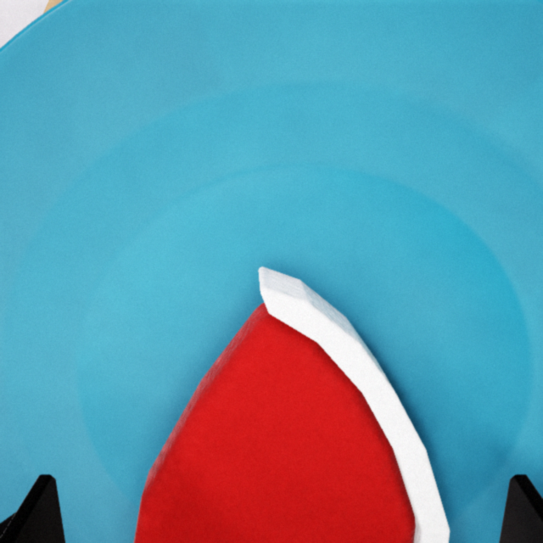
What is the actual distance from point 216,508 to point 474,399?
0.09 metres

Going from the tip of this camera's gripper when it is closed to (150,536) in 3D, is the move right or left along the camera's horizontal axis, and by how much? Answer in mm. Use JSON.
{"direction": "left", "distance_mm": 37}

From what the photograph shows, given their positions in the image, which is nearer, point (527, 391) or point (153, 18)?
point (153, 18)

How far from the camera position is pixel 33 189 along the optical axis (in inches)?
5.72

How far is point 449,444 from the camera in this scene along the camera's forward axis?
0.18 m

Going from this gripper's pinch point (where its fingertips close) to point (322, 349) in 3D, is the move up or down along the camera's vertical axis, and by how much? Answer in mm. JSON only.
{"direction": "up", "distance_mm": 23}

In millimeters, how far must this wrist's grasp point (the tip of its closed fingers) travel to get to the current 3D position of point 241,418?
31

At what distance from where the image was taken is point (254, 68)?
0.446 ft

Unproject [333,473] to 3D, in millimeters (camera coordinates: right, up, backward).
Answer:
(18, -58, -149)

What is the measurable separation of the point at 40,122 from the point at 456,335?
0.14m

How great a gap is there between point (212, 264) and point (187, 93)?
49mm

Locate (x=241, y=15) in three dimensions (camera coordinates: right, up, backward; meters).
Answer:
(-0.007, 0.063, -0.128)

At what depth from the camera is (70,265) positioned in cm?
15.6

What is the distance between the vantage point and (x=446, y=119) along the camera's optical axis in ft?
0.46

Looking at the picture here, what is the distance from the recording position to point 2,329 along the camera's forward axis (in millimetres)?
160

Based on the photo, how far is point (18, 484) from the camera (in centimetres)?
17.6

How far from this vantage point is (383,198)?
15.1cm

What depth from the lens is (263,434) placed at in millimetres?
145

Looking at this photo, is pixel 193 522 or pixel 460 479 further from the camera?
pixel 460 479

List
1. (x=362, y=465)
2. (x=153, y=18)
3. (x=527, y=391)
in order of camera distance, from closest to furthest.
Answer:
(x=153, y=18) < (x=362, y=465) < (x=527, y=391)

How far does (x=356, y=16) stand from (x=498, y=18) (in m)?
0.03

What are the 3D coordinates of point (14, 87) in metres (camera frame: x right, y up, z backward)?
(-0.065, 0.046, -0.131)

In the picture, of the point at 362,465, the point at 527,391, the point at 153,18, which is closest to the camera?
the point at 153,18

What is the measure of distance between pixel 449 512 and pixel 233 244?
12.3 centimetres

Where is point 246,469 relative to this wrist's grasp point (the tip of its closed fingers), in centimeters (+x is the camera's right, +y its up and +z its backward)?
(-0.9, -1.1, -3.3)

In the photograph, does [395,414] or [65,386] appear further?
[65,386]

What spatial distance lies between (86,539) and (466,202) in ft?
0.56
